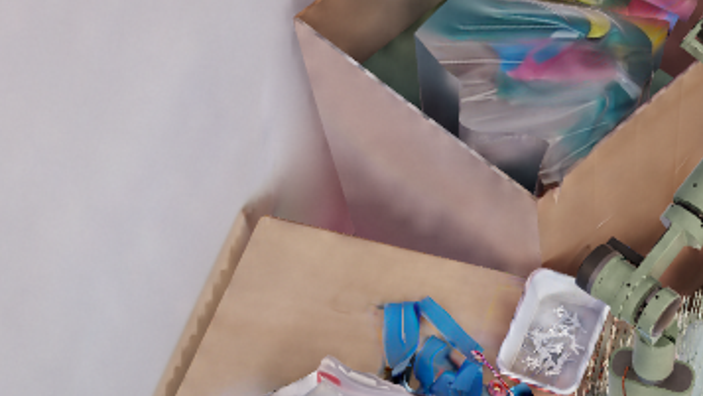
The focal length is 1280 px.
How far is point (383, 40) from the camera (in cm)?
206.9
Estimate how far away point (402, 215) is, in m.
2.109
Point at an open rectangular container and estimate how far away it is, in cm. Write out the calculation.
Position in the image: (534, 351)
Opposite edges: (514, 317), (594, 349)
Span in pixels = √((594 − 514)² + (349 − 317)²) = 86 px
True span ≈ 11.7 cm
Distance from the camera = focal length × true span / span in pixels = 1280 × 11.7 / 86 = 174.1 cm
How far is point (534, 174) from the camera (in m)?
1.732
